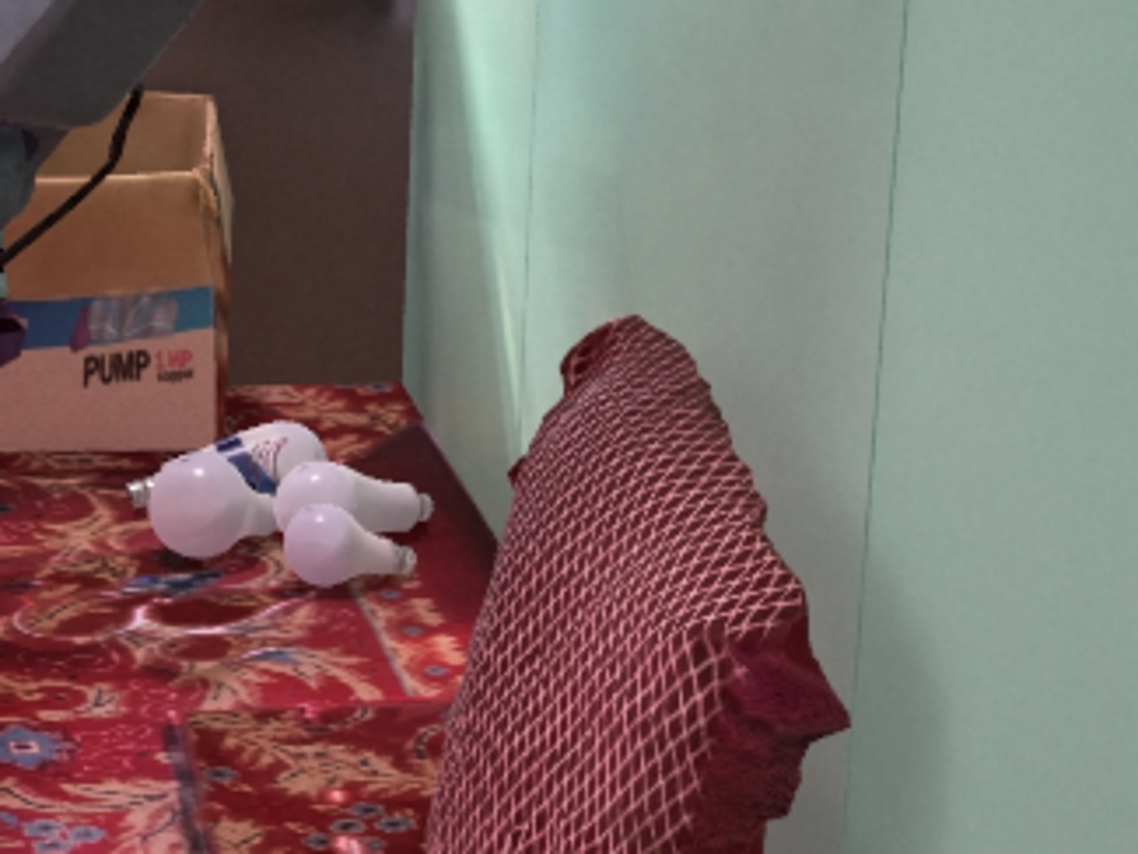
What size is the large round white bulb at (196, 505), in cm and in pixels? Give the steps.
Physical size ~ 8.0 cm
Endpoints: (150, 524), (247, 486)
Size in the image = sqrt((247 - 150)**2 + (524 - 486)**2) = 104 px
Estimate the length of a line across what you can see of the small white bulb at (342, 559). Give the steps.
Physical size ~ 5.2 cm
Endpoints: (326, 587), (362, 529)
Size in the image = sqrt((362 - 326)**2 + (587 - 529)**2) = 68 px
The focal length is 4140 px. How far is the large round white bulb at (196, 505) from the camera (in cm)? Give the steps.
Distance from the camera = focal length * physical size / size in the image = 4140 * 8.0 / 104 = 318.5 cm
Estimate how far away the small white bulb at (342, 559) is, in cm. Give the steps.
Distance from the camera = focal length * physical size / size in the image = 4140 * 5.2 / 68 = 316.6 cm
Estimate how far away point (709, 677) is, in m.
2.168
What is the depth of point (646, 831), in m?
2.199
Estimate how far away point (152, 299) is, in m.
3.378
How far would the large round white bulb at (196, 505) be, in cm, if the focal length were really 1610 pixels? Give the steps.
Distance from the camera = focal length * physical size / size in the image = 1610 * 8.0 / 104 = 123.8 cm
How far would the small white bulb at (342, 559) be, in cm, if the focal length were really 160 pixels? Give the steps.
Distance from the camera = focal length * physical size / size in the image = 160 * 5.2 / 68 = 12.2 cm
